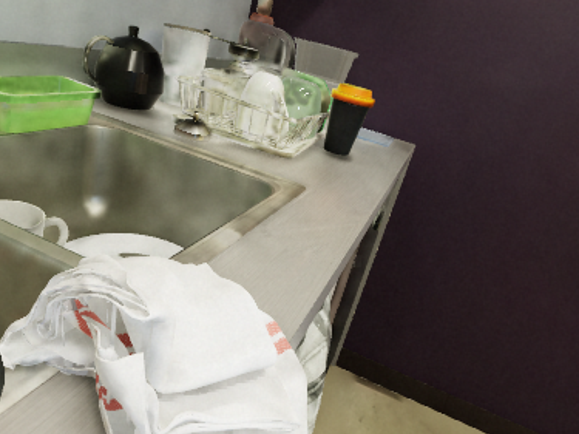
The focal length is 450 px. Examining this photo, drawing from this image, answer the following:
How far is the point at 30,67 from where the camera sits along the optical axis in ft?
2.63

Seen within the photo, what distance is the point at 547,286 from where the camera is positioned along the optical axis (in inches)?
57.16

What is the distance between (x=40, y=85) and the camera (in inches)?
30.05

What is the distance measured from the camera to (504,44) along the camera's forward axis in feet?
4.30

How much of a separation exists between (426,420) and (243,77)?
1.38 m

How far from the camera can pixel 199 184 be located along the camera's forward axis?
2.546 feet

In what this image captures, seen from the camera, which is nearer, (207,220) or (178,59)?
(207,220)

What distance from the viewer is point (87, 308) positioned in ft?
0.84

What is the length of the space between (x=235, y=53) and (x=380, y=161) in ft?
1.74

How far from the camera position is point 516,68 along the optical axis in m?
1.32

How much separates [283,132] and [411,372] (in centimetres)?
118.0

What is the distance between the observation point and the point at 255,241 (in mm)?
520

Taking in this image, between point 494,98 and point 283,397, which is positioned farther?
point 494,98

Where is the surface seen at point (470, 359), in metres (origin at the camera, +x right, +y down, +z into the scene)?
(0.648, 0.511, 1.607)

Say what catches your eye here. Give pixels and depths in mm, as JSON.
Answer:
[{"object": "green container", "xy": [37, 105], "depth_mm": 662}, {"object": "black cup", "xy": [355, 107], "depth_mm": 999}, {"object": "black teapot", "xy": [139, 82], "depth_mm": 923}, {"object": "white dish rack", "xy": [252, 138], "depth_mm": 926}]

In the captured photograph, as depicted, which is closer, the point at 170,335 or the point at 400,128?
the point at 170,335

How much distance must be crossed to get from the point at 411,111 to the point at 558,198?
0.51 m

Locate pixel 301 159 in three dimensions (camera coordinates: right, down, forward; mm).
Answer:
(25, -117, 924)
